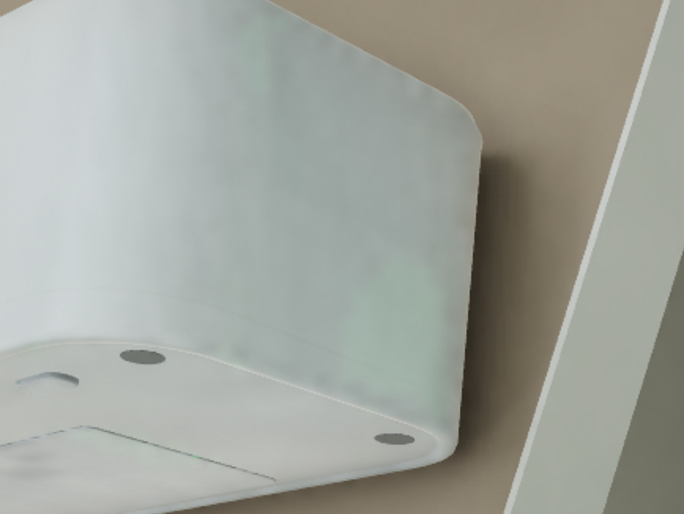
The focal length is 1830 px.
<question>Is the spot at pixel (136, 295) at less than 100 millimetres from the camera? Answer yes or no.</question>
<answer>no</answer>
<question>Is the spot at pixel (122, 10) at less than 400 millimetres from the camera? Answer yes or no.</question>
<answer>yes</answer>
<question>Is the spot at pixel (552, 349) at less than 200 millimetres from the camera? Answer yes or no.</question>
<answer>no</answer>
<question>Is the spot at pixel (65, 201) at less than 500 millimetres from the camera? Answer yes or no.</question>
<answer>yes</answer>
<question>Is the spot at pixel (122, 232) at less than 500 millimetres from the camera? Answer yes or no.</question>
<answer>yes</answer>
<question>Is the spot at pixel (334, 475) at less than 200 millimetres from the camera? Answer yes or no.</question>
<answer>no</answer>
